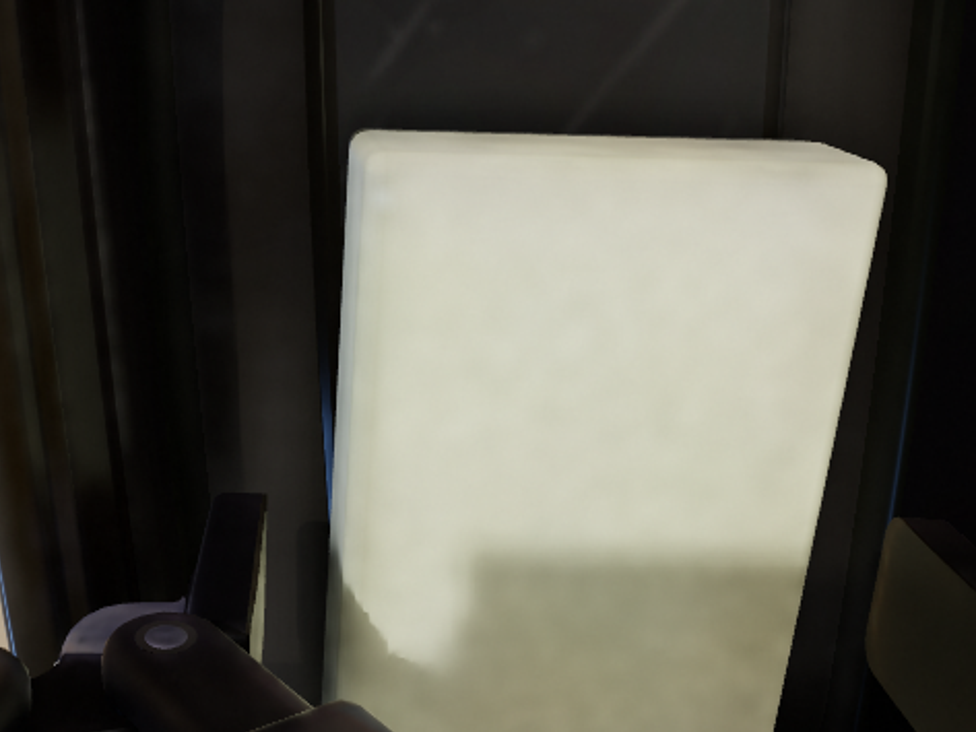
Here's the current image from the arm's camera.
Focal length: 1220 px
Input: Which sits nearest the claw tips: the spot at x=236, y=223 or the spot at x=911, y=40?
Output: The spot at x=236, y=223
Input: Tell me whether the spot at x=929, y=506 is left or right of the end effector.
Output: Right
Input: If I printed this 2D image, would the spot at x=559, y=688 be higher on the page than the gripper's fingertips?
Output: No
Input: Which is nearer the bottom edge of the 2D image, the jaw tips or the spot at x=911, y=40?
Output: The jaw tips
